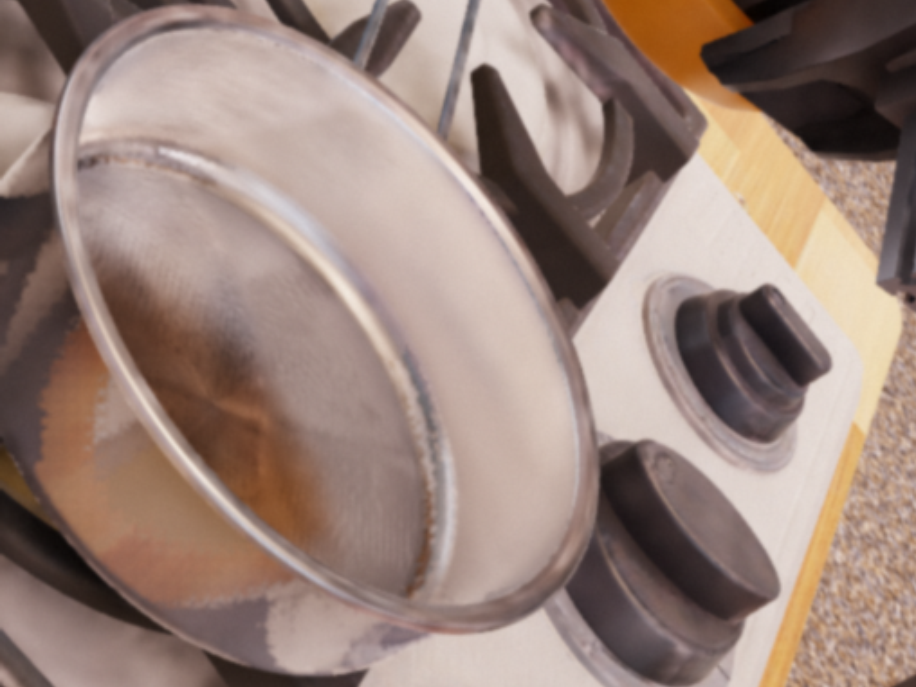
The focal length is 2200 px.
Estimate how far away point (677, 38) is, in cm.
34.2
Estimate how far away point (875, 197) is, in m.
2.107
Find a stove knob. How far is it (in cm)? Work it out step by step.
Position in the image: (754, 363)
Opposite edges: (701, 294), (798, 416)
Size in pixels = sqrt((798 - 701)^2 + (416 - 294)^2) = 156 px
Physical size ≈ 3.3 cm
Depth = focal length * physical size / size in pixels = 2200 * 3.3 / 156 = 46.5 cm
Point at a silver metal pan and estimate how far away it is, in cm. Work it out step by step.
Position in the image: (217, 282)
Opposite edges: (208, 5), (349, 672)
Size in pixels = sqrt((349 - 208)^2 + (672 - 5)^2) = 682 px
Physical size ≈ 9.5 cm
Depth = focal length * physical size / size in pixels = 2200 * 9.5 / 682 = 30.6 cm
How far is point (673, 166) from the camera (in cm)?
48.0
